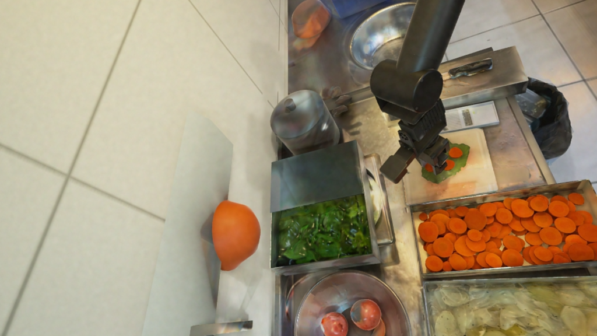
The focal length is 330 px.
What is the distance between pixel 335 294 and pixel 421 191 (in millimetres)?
343

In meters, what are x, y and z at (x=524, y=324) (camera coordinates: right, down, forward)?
(0.439, 0.304, 0.631)

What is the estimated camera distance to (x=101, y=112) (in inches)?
19.57

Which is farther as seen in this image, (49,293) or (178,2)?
(178,2)

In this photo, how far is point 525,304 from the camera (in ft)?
2.103

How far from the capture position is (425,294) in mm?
713

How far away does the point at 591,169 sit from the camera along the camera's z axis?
57.04 inches

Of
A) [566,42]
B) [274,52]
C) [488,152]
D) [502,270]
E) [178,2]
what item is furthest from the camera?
[566,42]

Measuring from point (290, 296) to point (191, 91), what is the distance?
22.66 inches

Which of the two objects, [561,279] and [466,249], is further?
[466,249]

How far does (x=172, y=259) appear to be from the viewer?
0.542m

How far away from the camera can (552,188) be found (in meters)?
0.708

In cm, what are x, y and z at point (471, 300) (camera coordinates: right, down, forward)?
(36.6, 27.8, 68.5)

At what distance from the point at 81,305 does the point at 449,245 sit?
0.692 meters

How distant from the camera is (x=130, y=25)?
0.596m

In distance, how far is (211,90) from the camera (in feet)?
2.610

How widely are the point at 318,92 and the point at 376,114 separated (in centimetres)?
29.9

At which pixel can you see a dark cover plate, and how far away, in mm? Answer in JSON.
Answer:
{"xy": [305, 174], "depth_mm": 851}
